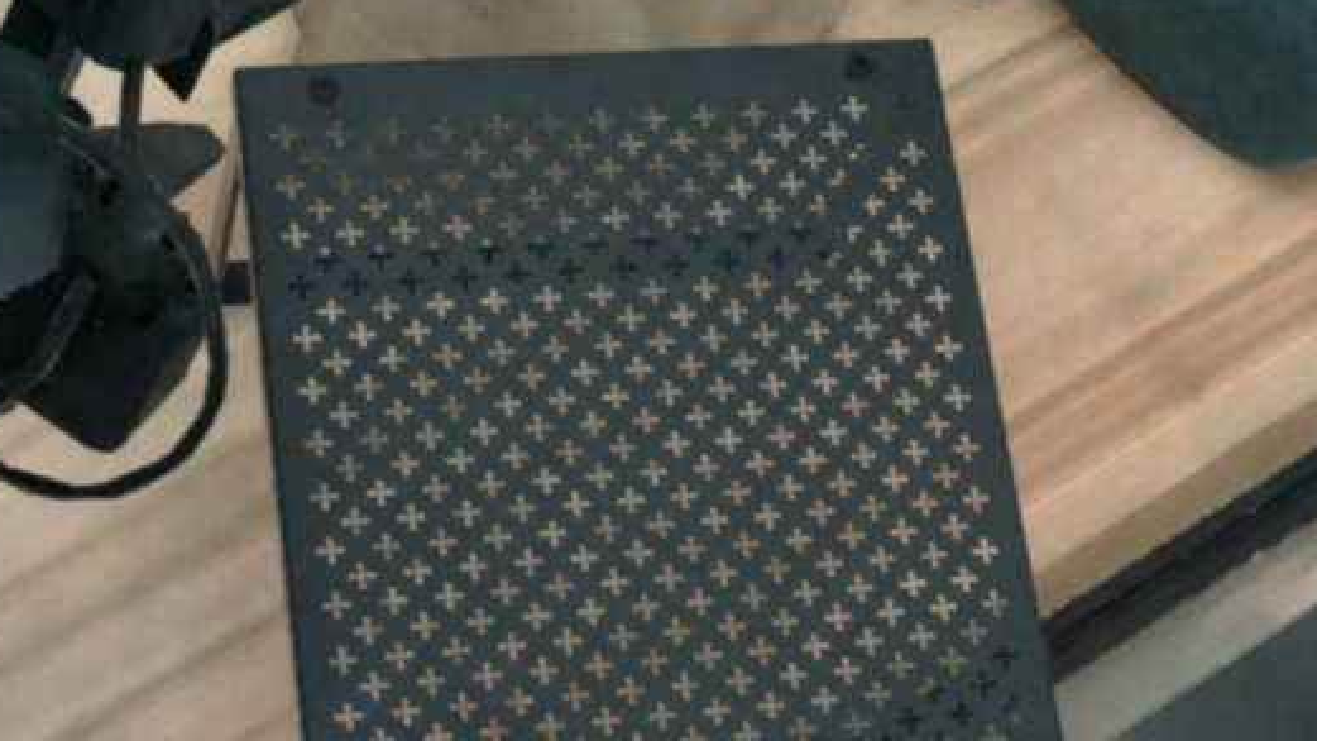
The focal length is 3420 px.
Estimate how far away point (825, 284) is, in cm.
102.8
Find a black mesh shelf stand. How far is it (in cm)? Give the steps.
Location: (314, 99)
Edge pixels: (266, 419), (998, 388)
Span in pixels = sqrt((998 - 266)^2 + (419 - 388)^2) = 733 px
True span ≈ 21.8 cm
Depth = focal length * true span / span in pixels = 3420 * 21.8 / 733 = 101.7 cm
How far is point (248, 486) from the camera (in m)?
1.106
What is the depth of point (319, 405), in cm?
97.7
